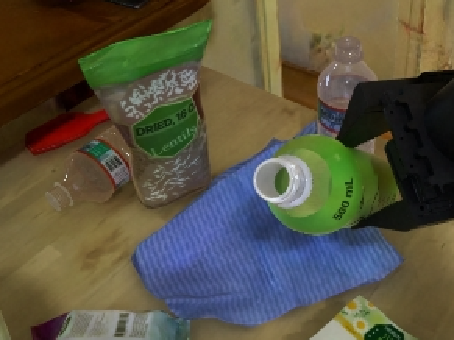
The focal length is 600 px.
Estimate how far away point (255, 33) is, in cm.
127.6
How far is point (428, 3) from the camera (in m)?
1.990
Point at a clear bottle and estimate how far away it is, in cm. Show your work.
Position in the image: (108, 156)
Opposite edges: (74, 153), (105, 200)
Size in the image = sqrt((105 - 74)^2 + (200 - 153)^2) = 56 px
True size: about 6.5 cm
Distance = focal length * true size / size in the image = 600 * 6.5 / 56 = 69.6 cm
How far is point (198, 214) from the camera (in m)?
0.633
